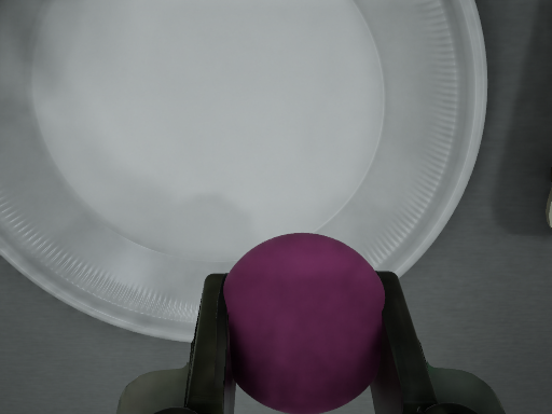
Find the depth of the purple ball at (292, 364). (in centimetres) A rough figure will do. Tell me briefly. -> About 10 centimeters.
Tell me how much more distant the surface at (513, 204) is than the surface at (252, 256). (in centimetres) A rough figure will do. Tell me briefly. -> Estimated 14 centimeters.
Can you tell how far the surface at (335, 16) is from the camera in centimetres? A rough figure will do. Tell me briefly. -> 21 centimeters, roughly.
In terms of distance to the camera, which is greater: the surface at (149, 161) or the surface at (212, 306)? Tell me briefly. -> The surface at (149, 161) is further away.
Does the surface at (480, 61) sit beyond the 30 centimeters mark from the camera? Yes or no? -> No.
Estimate the distance between the camera and the surface at (100, 23). (in centimetres) A rough figure will do. Tell me briefly. -> About 21 centimeters from the camera.
How far do you reckon the purple ball at (292, 364) is from the surface at (100, 23) in centimetres? A rough figure will do. Tell me briefly. -> Somewhere around 17 centimeters.
What's the straight distance from the surface at (480, 61) over to the surface at (335, 16) in centimetres? A rough figure will do. Tell me briefly. -> About 6 centimeters, straight-line.
